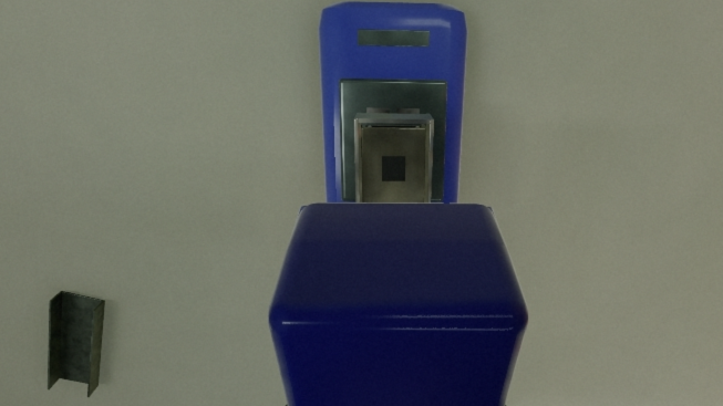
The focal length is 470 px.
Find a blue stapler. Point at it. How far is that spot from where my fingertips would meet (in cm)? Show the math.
Where the fingertips would meet: at (392, 396), depth ≈ 9.6 cm
Blue stapler: at (425, 298), depth ≈ 3.7 cm
Ahead = object depth - fingertip depth = 3.7 - 9.6 = -5.9 cm
Right of the fingertips ≈ 0.4 cm
Down from the fingertips ≈ -3.0 cm
Total distance = √(ahead² + right² + down²) = √((-5.9)² + 0.4² + (-3.0)²) = 6.6 cm
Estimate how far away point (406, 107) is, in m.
0.107
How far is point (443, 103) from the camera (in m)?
0.107
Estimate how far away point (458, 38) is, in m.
0.106
